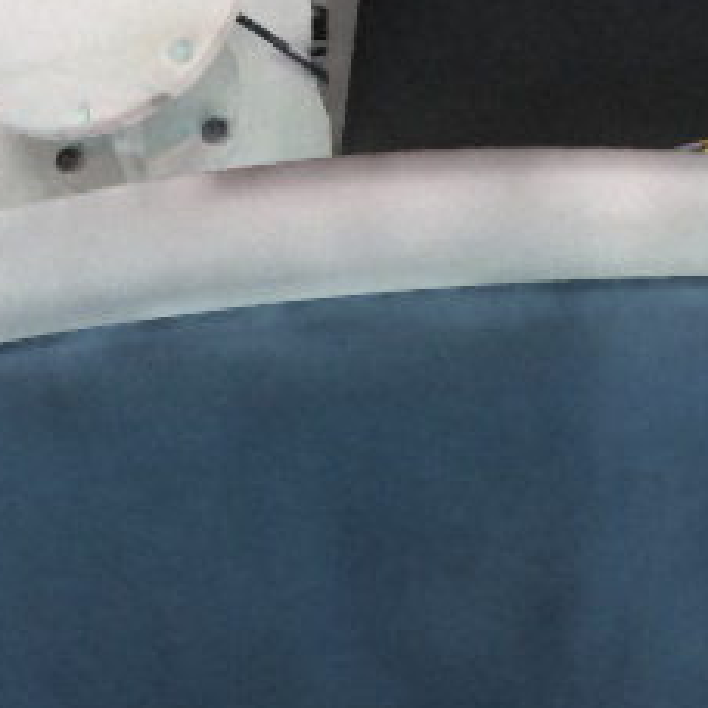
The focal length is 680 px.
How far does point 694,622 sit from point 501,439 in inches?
1.37

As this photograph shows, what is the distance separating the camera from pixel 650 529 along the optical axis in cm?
6.7

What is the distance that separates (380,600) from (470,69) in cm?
14.5

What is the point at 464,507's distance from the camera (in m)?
0.066

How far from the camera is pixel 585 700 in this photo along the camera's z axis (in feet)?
0.230

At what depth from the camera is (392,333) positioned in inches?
2.49

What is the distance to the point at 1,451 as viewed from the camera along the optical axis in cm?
6.3

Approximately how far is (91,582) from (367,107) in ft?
0.604

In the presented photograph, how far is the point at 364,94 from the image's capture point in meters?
0.196

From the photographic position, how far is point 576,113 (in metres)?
0.214

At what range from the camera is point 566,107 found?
0.676 ft

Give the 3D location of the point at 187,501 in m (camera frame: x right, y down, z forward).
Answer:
(-0.016, 0.014, 0.065)

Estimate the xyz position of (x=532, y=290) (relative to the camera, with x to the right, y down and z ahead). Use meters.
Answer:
(0.017, -0.006, 0.065)

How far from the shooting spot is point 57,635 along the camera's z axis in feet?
0.218

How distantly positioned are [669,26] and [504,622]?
12.2 cm

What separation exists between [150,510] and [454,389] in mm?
32

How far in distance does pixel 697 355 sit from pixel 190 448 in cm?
5.2

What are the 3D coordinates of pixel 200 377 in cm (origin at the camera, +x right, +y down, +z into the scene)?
(-1.4, 0.2, 6.3)
